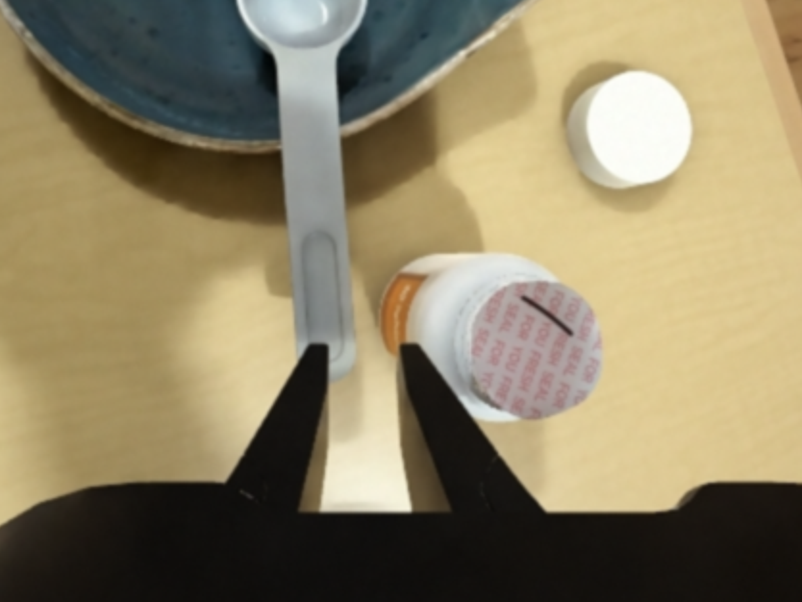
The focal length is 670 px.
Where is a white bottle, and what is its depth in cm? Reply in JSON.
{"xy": [543, 354], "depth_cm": 17.6}
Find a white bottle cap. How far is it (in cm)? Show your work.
Location: (647, 124)
Endpoints: (611, 79), (645, 182)
Apparent size = sqrt((645 - 611)^2 + (182 - 79)^2) = 108 px
Real size ≈ 4.2 cm
Distance from the camera = focal length * real size / apparent size = 670 * 4.2 / 108 = 26.1 cm
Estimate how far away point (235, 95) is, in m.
0.240
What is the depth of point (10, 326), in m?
0.238
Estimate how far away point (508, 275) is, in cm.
18.6
